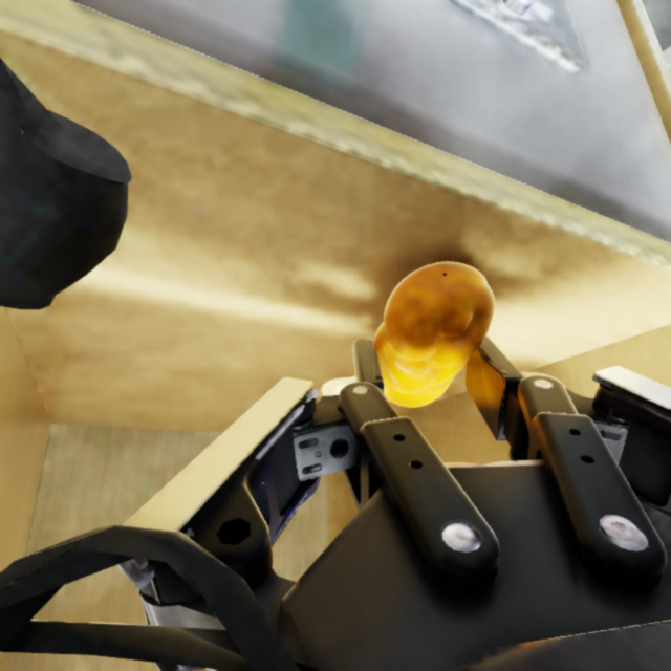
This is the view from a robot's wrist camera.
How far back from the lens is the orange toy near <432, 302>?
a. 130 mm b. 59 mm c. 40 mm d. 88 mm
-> a
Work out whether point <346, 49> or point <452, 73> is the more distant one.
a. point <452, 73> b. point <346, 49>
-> a
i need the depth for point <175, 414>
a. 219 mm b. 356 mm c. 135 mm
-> b
